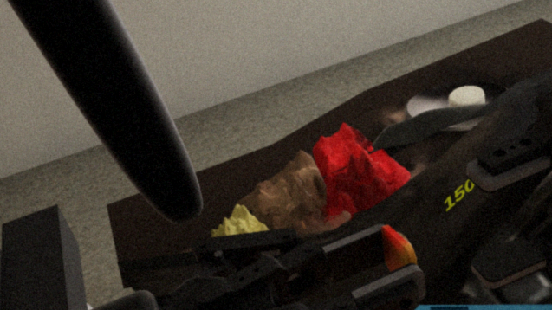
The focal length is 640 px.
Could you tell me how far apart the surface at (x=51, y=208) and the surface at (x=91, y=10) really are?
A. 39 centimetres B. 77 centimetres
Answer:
A.
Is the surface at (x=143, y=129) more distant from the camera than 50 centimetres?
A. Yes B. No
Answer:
A.
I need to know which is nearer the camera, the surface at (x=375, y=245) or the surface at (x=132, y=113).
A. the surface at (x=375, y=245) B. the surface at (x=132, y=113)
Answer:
A.
